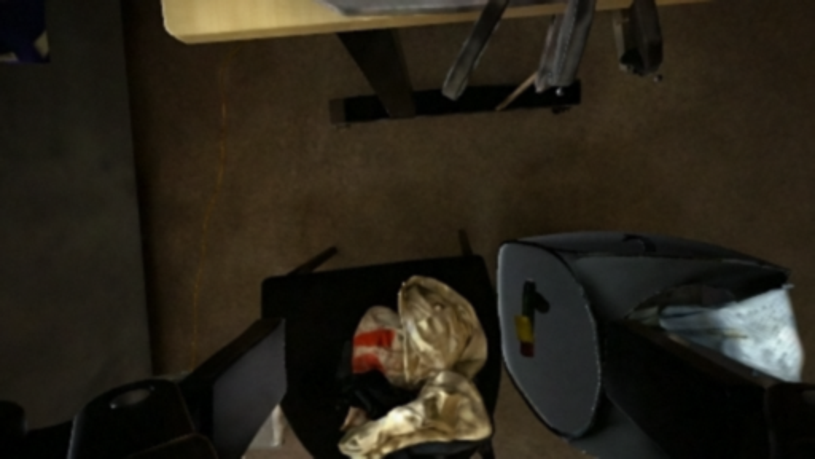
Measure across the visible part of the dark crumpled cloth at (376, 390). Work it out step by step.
True size ≈ 6.2 cm
Opposite edges: (364, 410), (386, 376)
Size in the image = √((386 − 364)² + (410 − 376)²) = 40 px
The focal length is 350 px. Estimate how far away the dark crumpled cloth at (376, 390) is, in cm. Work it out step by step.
Distance from the camera = focal length × true size / size in the image = 350 × 6.2 / 40 = 54.2 cm
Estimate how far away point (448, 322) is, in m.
0.585
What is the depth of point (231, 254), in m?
1.187
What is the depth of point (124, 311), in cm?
100.3
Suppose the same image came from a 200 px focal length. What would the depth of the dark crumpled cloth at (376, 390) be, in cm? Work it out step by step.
Distance from the camera = focal length × true size / size in the image = 200 × 6.2 / 40 = 31.0 cm
